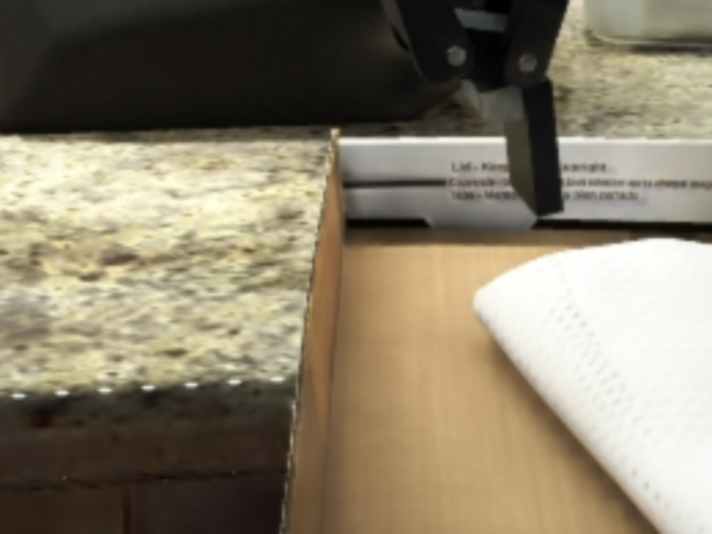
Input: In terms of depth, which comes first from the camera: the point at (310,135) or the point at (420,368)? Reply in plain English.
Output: The point at (420,368), it seems.
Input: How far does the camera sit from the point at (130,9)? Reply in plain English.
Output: Estimated at 86.2 centimeters.
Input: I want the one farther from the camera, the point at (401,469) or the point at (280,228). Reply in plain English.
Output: the point at (280,228)
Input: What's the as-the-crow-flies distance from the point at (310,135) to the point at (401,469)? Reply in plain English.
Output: Roughly 35.5 centimeters.
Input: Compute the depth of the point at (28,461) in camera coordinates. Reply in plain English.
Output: It's roughly 59.9 centimeters from the lens.
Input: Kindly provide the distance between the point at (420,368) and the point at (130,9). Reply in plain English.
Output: 31.7 centimeters
